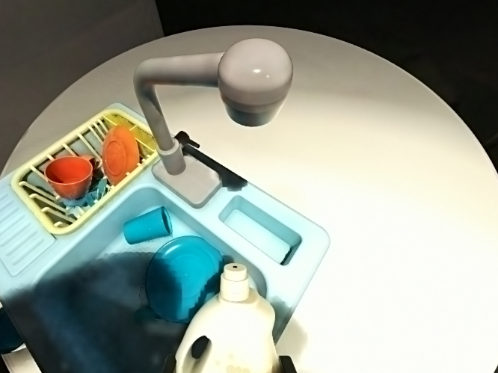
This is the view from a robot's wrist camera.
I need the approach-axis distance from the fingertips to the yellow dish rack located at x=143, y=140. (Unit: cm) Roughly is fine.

Looks like 22 cm.

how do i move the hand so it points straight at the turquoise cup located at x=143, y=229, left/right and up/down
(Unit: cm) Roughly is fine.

I'd say 10 cm to the left and 6 cm up.

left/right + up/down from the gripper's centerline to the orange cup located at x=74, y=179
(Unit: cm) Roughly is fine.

Roughly 24 cm to the left and 12 cm up.

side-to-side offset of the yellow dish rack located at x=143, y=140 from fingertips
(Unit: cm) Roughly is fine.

About 13 cm to the left, I think.

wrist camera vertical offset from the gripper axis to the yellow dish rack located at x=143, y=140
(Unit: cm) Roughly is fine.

Move 19 cm up.

